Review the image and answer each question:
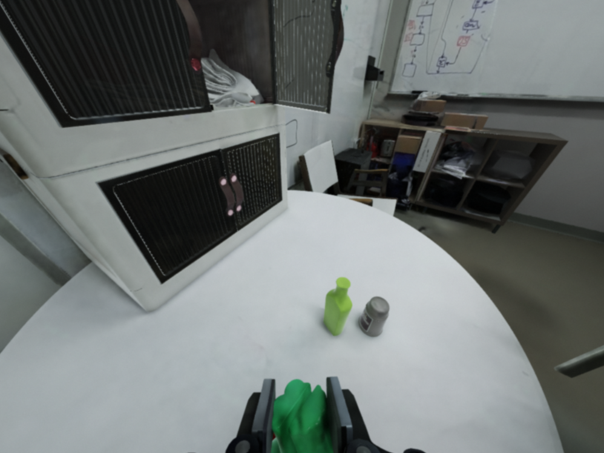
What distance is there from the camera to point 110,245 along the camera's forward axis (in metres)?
0.280

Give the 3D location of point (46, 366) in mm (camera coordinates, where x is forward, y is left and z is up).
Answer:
(298, 393, -214)

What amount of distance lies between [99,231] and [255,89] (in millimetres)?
402

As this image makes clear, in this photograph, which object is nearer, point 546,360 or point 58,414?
point 58,414

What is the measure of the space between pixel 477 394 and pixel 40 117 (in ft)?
2.093

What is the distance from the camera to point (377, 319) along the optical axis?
318 mm

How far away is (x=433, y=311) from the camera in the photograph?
0.389 m

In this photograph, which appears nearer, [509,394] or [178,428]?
[178,428]

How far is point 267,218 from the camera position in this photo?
0.603m

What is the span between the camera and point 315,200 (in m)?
0.742

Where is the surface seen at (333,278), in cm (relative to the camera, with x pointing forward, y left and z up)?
(44.7, -7.3, -12.0)

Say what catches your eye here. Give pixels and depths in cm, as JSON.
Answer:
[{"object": "toy pepper shaker", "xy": [374, 315], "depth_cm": 31.8}]

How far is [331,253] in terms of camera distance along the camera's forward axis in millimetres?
514

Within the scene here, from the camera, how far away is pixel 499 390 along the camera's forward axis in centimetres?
28.9

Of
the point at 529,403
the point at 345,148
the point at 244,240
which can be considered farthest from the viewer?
the point at 345,148

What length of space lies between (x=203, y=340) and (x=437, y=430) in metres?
0.364

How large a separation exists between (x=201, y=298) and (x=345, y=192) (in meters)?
1.383

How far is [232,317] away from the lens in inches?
14.45
